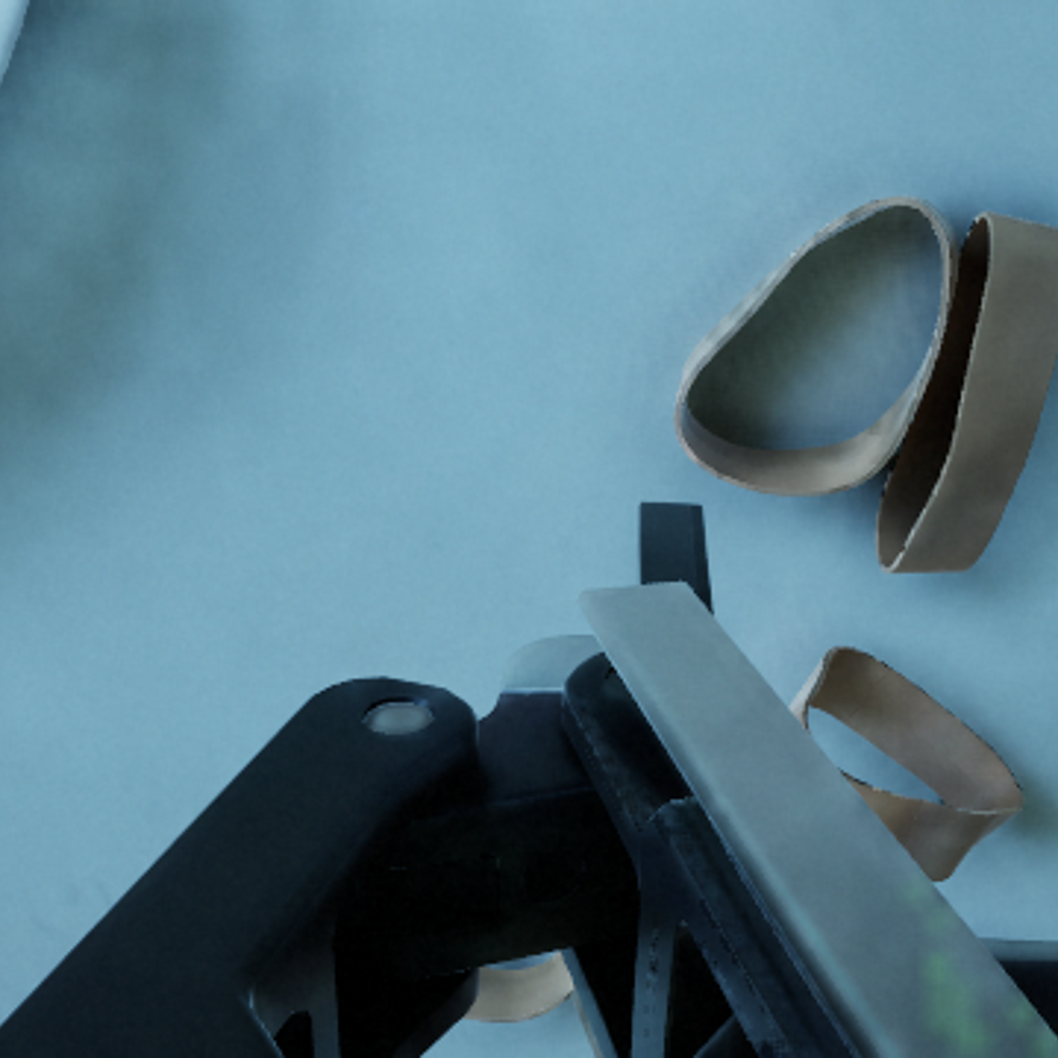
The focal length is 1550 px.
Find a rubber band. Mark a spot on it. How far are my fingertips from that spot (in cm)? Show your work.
Where the fingertips would meet: pixel (896, 584), depth: about 17.4 cm
Rubber band: pixel (1003, 383), depth: about 21.7 cm
Forward = object depth - fingertip depth = 21.7 - 17.4 = 4.3 cm
Right of the fingertips: about 2.1 cm
Down from the fingertips: about -2.7 cm
Distance = sqrt(forward^2 + right^2 + down^2) = sqrt(4.3^2 + 2.1^2 + (-2.7)^2) = 5.5 cm
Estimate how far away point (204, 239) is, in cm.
22.4
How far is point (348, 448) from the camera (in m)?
0.24
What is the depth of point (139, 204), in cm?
22.2
